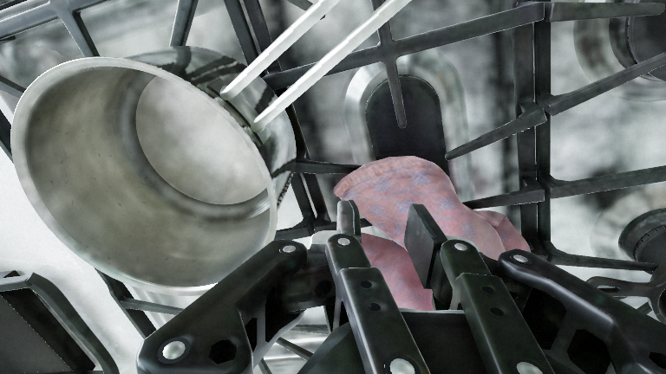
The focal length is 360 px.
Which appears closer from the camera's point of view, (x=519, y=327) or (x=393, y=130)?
(x=519, y=327)

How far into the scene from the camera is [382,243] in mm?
362

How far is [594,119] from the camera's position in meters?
0.351

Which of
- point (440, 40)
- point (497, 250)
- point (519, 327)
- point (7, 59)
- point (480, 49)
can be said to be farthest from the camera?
point (7, 59)

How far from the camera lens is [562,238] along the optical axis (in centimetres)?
41.9

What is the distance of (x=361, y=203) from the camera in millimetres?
322

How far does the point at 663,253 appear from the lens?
0.367 meters

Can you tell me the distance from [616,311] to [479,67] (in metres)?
0.289

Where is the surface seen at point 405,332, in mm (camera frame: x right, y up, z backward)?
(16, -32, -80)

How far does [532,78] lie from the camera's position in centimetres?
29.6

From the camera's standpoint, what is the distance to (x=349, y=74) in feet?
1.170

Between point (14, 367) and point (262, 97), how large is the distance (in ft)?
2.283

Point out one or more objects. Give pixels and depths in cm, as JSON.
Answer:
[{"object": "silver pot", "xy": [128, 203], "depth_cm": 31.6}]

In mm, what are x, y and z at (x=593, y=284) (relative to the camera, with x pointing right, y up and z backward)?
(235, -88, -328)

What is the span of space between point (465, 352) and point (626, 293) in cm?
34.2

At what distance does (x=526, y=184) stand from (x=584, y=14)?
0.141 m

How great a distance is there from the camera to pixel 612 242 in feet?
1.319

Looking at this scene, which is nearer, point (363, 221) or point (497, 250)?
point (497, 250)
